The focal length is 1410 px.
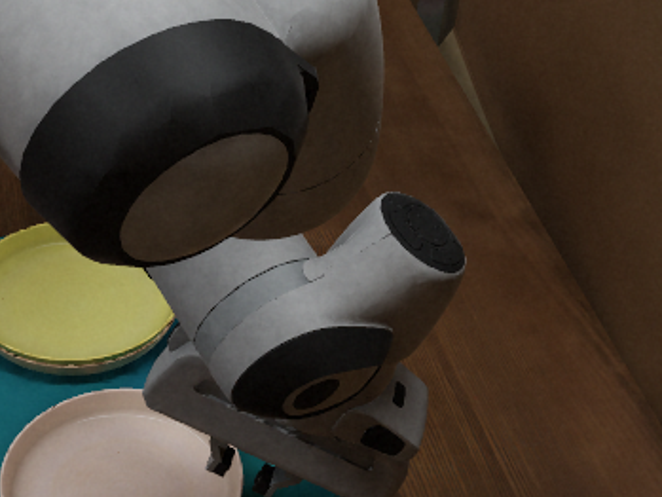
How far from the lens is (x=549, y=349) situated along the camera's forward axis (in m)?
1.31

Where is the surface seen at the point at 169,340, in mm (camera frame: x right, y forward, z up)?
(-113, 1009, -64)

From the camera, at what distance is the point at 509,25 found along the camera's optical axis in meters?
1.59

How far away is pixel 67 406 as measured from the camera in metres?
1.17

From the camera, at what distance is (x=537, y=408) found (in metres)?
1.25

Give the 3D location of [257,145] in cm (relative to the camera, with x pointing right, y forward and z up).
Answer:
(-2.5, 48.4, 3.5)

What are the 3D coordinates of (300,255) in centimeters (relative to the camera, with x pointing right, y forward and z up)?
(-1.9, 88.3, -0.4)

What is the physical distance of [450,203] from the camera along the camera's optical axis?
1463 mm

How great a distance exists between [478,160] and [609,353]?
11.94 inches

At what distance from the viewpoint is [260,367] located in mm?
849

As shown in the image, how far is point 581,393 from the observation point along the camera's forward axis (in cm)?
127.4

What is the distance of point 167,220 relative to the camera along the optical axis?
48.3 centimetres

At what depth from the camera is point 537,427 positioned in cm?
123.6
